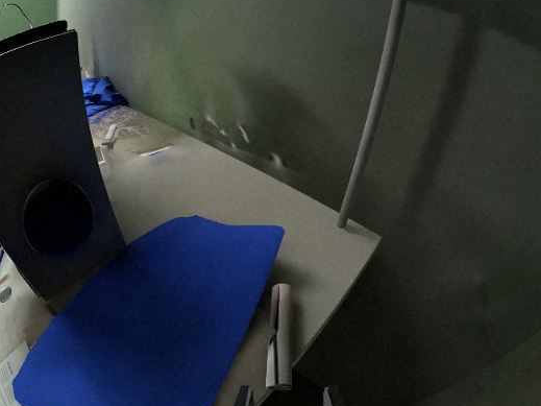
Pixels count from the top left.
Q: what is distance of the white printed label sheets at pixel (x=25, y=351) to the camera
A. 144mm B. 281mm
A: A
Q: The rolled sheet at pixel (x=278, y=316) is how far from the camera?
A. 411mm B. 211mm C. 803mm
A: B
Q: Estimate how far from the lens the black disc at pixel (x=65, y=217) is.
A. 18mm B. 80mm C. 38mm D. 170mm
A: D
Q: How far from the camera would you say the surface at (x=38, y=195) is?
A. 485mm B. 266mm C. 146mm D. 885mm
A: C
